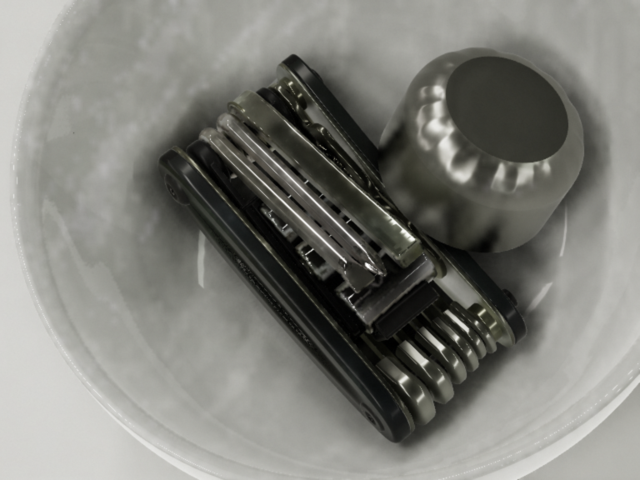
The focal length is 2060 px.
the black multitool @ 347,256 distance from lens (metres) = 0.467
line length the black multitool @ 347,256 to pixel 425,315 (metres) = 0.035
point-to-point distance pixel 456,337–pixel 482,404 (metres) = 0.019
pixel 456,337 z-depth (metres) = 0.480
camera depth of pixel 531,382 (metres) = 0.484
